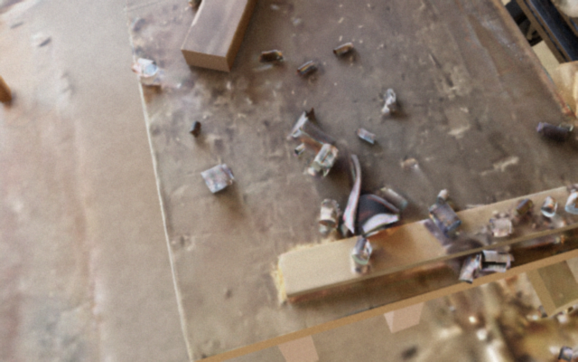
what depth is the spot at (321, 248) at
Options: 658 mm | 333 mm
658 mm
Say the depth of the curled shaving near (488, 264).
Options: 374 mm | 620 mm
620 mm
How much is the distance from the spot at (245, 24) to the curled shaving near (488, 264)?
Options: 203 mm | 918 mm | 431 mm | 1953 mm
431 mm
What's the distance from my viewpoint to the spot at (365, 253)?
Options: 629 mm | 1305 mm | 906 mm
629 mm
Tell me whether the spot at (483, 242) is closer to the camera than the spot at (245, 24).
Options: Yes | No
Yes
